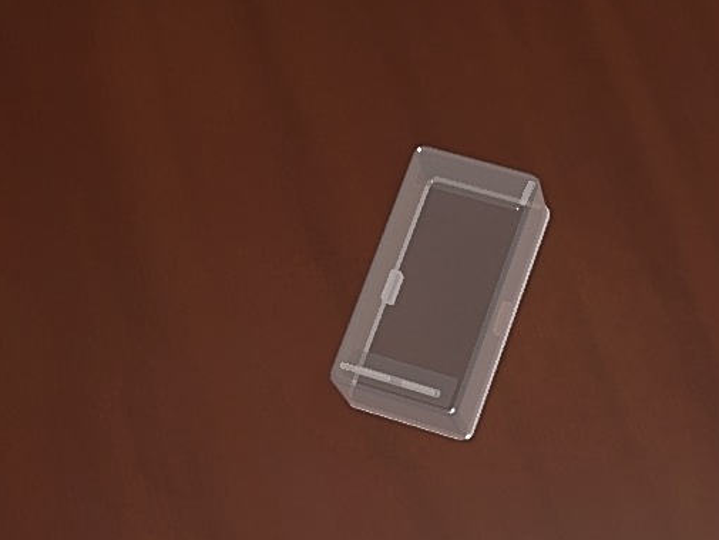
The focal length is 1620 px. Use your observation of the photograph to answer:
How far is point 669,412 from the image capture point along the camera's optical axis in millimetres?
374

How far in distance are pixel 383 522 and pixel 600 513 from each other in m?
0.051

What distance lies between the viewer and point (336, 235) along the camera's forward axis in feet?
1.334

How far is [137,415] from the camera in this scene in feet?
1.315

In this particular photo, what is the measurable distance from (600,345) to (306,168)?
0.089m

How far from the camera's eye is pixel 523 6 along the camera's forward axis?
0.418 m

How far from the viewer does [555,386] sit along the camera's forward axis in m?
0.381

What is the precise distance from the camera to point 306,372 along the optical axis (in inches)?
15.57

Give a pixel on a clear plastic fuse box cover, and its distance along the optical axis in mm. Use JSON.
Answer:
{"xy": [453, 338], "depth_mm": 369}

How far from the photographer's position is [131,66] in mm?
435

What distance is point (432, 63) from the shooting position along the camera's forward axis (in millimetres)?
418

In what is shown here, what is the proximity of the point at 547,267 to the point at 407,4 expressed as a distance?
0.271 ft

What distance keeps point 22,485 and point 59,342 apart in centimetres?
3.7

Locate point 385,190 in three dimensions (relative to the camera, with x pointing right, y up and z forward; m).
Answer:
(0.007, 0.020, 0.408)

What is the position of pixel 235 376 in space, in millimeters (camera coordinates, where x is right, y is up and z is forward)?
(-30, -26, 399)
